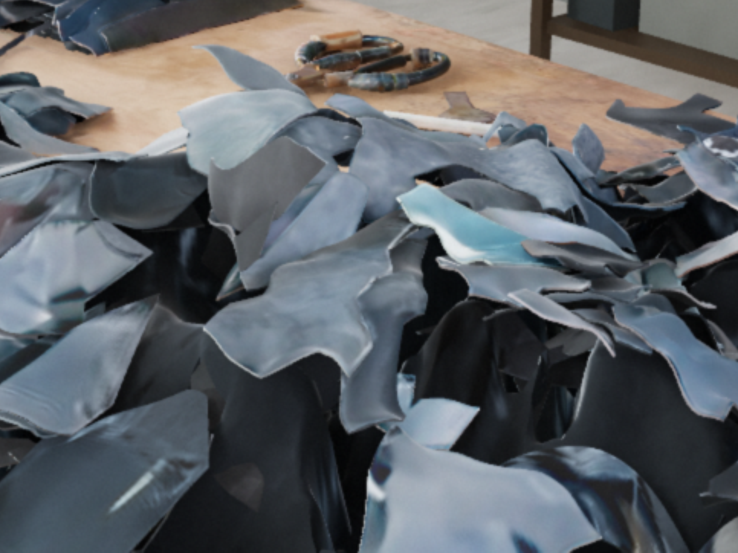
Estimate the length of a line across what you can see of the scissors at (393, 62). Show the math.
Actual size ≈ 12.5 cm
Edge pixels: (293, 56), (450, 66)
Apparent size = √((450 − 293)² + (66 − 56)²) = 157 px
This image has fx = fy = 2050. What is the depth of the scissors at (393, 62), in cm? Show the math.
Depth = focal length × actual size ÷ apparent size = 2050 × 12.5 ÷ 157 = 163.2 cm
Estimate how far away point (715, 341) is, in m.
1.014
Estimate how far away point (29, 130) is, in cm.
147.6
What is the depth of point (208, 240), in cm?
109.4
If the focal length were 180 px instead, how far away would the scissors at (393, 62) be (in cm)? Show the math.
Depth = focal length × actual size ÷ apparent size = 180 × 12.5 ÷ 157 = 14.3 cm
